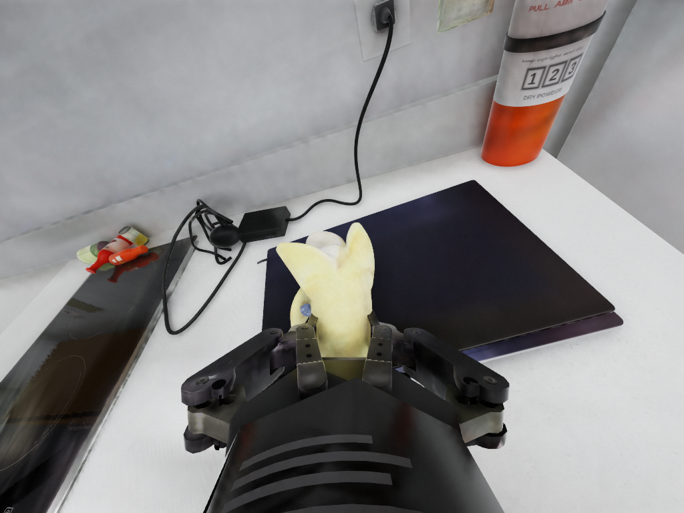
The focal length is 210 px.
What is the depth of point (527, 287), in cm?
21.5
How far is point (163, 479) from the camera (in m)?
0.22
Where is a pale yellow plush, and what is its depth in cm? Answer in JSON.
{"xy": [343, 292], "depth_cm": 15.9}
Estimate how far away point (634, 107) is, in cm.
28.3
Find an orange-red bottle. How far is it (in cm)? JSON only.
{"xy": [143, 249], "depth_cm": 48.8}
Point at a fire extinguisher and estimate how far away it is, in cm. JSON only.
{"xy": [564, 36], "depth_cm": 22.7}
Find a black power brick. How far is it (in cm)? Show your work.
Location: (262, 224)
Edges: (239, 229), (285, 220)
Size in pixels = sqrt((285 - 239)**2 + (229 - 220)**2) = 47 px
True size ~ 9.3 cm
Distance = focal length * true size / size in pixels = 210 * 9.3 / 47 = 41.6 cm
